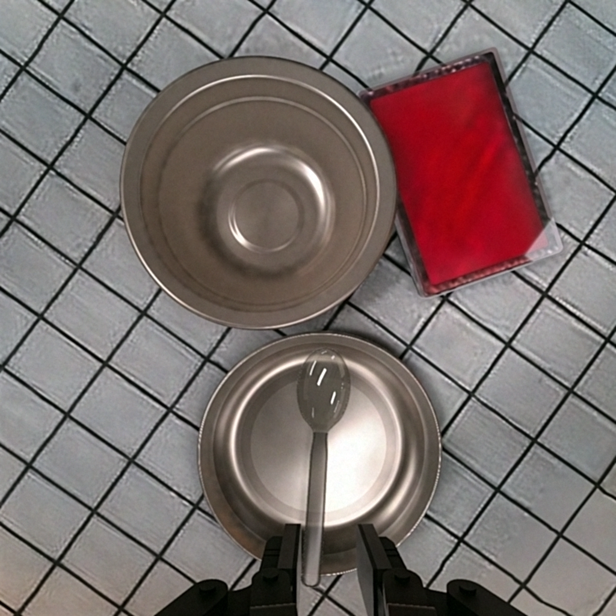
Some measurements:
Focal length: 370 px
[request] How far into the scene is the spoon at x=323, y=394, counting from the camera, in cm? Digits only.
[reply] 22.3
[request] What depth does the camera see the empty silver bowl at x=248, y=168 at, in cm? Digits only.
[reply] 22.3
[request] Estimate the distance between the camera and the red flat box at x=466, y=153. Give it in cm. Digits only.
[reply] 21.2
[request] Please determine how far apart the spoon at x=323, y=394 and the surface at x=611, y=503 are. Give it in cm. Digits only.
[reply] 19.0
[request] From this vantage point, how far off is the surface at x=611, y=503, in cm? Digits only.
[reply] 22.9
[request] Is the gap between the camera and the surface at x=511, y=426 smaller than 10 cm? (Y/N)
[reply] N
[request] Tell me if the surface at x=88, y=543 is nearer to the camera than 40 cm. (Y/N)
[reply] Y
